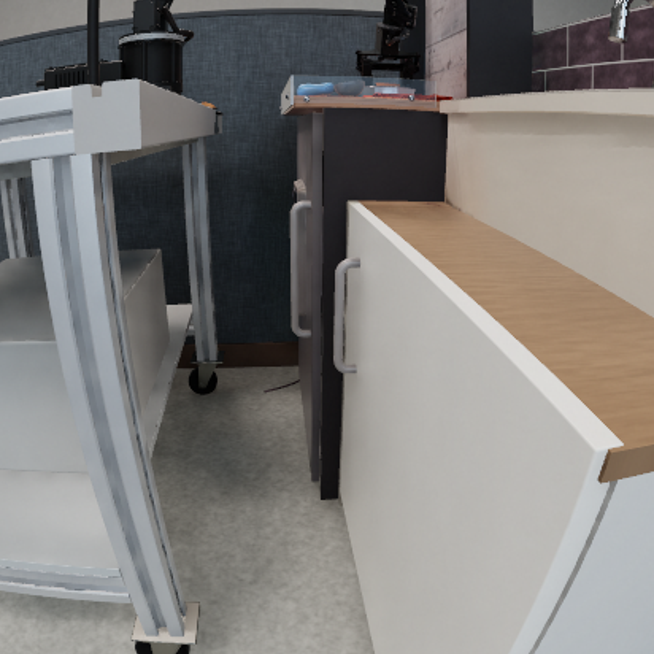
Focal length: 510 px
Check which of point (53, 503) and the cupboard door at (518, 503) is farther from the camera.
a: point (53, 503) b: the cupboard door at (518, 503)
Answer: a: point (53, 503)
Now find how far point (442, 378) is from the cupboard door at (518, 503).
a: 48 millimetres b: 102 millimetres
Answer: b: 102 millimetres
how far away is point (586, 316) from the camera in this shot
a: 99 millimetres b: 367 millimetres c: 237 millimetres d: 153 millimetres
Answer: c: 237 millimetres
